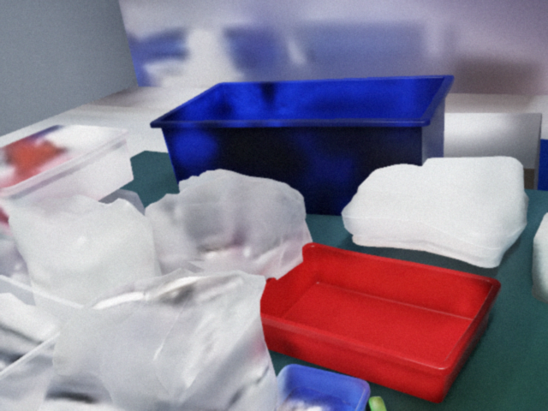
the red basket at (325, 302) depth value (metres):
0.77
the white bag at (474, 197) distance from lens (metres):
0.82
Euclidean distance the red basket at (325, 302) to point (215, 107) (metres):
0.58
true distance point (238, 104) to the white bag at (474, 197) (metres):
0.59
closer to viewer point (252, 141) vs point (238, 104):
point (252, 141)
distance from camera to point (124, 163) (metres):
0.84
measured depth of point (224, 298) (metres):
0.53
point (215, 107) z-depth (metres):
1.21
